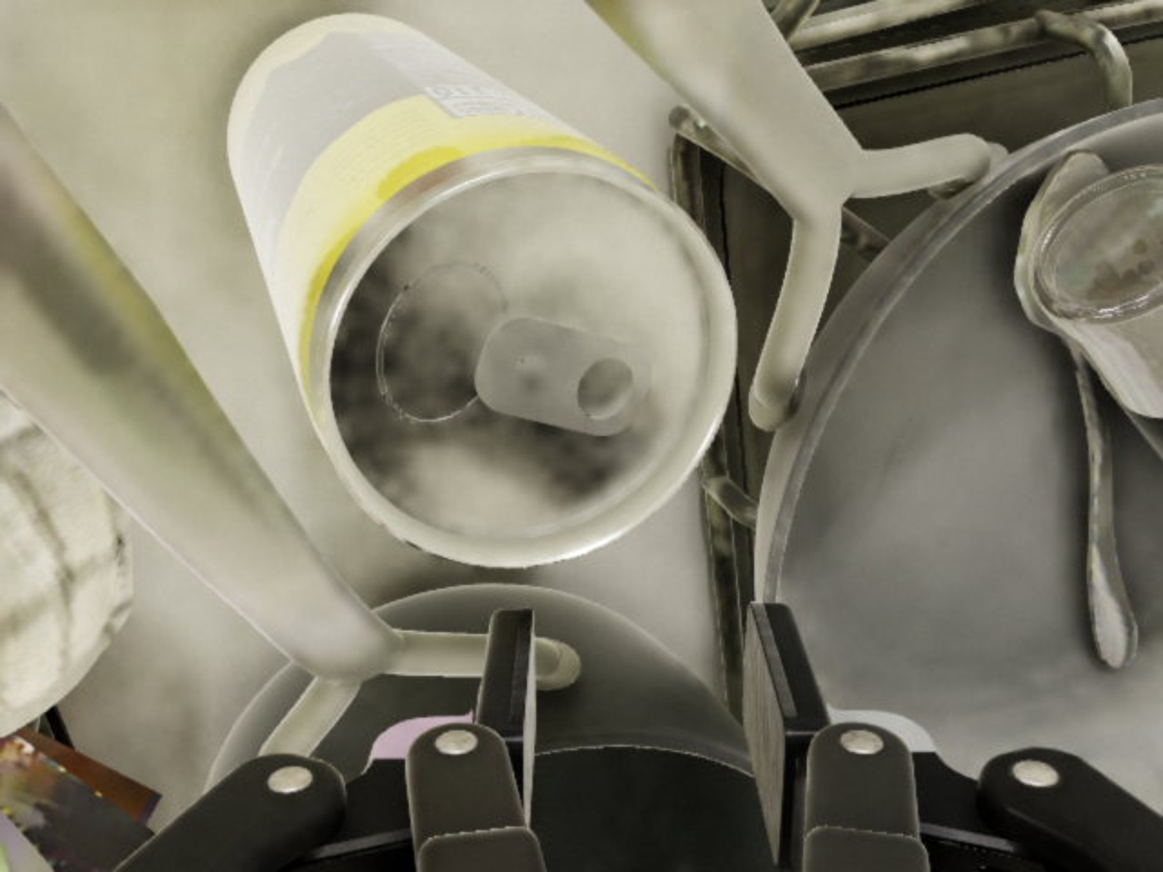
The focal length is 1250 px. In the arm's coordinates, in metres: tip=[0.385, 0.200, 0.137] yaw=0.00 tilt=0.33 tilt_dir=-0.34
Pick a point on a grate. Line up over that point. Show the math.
Grate: pixel (1116, 80)
Spot straight below the gripper: (444, 347)
Error right in the image ≈ 0.159 m
Error up in the image ≈ 0.062 m
Image right, in the arm's axes = (cos(yaw), sin(yaw)) = (cos(0.00), sin(0.00)) = (1.000, 0.000)
Image up, in the arm's axes = (-sin(yaw), cos(yaw)) = (0.000, 1.000)
Move = error right × image right + error up × image up = 0.159 × (1.000, 0.000) + 0.062 × (0.000, 1.000) = (0.159, 0.062) m
New position = tip + move = (0.385, 0.200) + (0.159, 0.062) = (0.544, 0.262) m
Length of the move = √(0.159² + 0.062²) = 0.171 m
Already lined up (within 0.02 m)? 0.171 ≥ 0.02, so no
